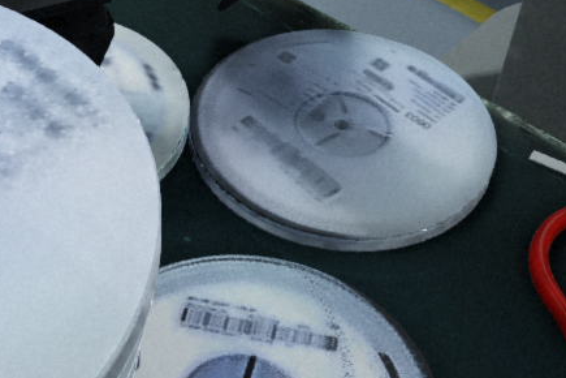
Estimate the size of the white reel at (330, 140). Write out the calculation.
Real size ≈ 17.7 cm
Edge pixels: (188, 140), (497, 140)
Size in pixels = 497 − 188 = 309 px
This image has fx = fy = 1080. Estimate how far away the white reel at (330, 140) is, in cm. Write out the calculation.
Depth = focal length × real size / size in pixels = 1080 × 17.7 / 309 = 61.9 cm
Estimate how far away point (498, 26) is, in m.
1.270
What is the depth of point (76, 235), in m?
0.236
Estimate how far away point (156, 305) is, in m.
0.521
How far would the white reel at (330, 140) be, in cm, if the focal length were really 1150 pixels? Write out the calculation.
Depth = focal length × real size / size in pixels = 1150 × 17.7 / 309 = 65.9 cm
